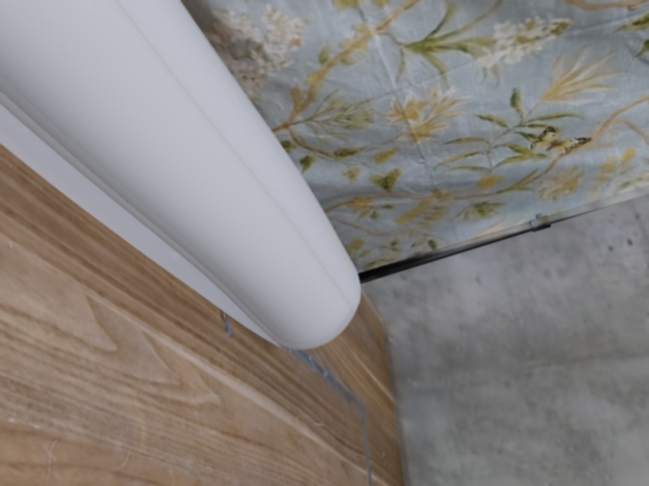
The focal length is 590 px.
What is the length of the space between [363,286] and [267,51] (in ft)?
2.31

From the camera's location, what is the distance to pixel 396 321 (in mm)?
1174

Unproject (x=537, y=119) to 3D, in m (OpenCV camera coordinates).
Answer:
(0.286, -0.166, 0.785)

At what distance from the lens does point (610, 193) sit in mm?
986

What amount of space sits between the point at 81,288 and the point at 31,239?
43 millimetres

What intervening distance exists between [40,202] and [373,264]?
81.2cm

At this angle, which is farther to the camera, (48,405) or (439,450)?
(439,450)

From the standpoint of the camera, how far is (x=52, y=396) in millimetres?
301

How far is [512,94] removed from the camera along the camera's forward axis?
73.4cm

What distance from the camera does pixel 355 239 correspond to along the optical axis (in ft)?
3.31

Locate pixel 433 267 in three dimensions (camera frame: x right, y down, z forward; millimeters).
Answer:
(224, 50, 1210)

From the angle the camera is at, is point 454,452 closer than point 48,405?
No

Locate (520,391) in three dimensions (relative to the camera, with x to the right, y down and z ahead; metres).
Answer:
(0.345, 0.261, 1.029)

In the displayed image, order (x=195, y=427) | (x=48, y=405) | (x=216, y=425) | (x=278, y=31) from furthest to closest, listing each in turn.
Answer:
1. (x=278, y=31)
2. (x=216, y=425)
3. (x=195, y=427)
4. (x=48, y=405)

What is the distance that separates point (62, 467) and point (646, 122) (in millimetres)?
842

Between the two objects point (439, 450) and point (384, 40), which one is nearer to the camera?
point (384, 40)

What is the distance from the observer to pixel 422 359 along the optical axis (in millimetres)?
1116

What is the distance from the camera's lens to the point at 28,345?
294mm

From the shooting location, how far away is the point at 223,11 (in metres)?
0.57

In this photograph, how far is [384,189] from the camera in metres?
0.88

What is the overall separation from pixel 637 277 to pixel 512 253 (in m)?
0.22

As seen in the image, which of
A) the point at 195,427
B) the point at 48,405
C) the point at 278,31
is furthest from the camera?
the point at 278,31

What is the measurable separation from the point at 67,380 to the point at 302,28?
1.391 feet
